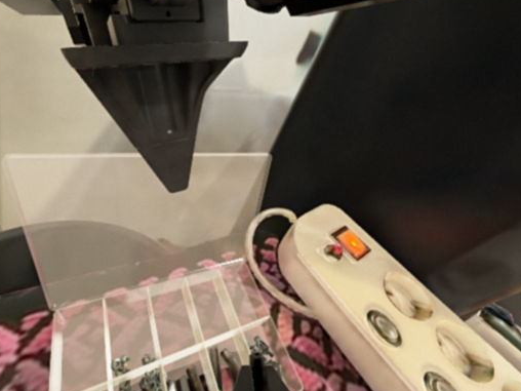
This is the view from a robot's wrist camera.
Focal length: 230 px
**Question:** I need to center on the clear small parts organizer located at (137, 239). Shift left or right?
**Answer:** Left

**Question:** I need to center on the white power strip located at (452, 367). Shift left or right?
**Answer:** Right

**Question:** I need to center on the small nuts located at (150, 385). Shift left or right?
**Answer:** Left

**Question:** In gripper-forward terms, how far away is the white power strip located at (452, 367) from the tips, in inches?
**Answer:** Roughly 1.9 in

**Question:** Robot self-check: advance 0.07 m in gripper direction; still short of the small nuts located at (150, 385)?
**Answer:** No

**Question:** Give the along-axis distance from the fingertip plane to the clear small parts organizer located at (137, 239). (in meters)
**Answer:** Roughly 0.048 m

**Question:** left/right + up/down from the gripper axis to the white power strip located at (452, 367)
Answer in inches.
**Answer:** 5.5 in right, 1.8 in down

